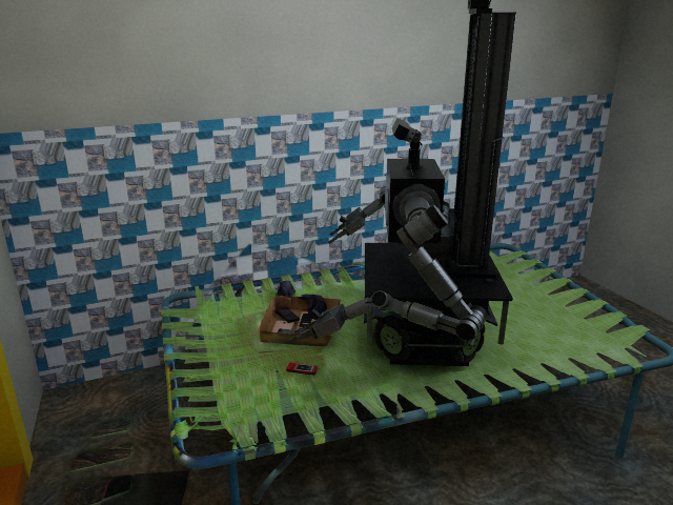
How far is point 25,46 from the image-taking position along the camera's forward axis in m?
2.117

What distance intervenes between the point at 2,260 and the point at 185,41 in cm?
116.9

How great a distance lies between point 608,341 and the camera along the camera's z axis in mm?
2234

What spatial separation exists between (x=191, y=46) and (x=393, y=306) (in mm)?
1443

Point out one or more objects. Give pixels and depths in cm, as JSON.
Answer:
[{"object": "cardboard box", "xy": [272, 317], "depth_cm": 243.5}]

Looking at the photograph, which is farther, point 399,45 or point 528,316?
point 399,45

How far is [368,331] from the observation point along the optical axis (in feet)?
6.381

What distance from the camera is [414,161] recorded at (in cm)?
192.8

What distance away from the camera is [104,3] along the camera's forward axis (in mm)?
2167

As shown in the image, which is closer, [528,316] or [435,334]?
[435,334]

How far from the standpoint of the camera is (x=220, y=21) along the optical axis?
7.715ft

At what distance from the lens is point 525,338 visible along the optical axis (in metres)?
2.273

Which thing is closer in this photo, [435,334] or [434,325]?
[434,325]

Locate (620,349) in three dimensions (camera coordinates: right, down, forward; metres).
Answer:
(1.111, 0.380, 2.162)

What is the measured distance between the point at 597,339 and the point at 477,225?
2.510ft

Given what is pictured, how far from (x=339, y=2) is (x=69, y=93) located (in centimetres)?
122.7

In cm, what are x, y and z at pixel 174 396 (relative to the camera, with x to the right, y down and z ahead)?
(-54.7, 48.3, 186.3)

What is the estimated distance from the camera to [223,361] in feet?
6.963
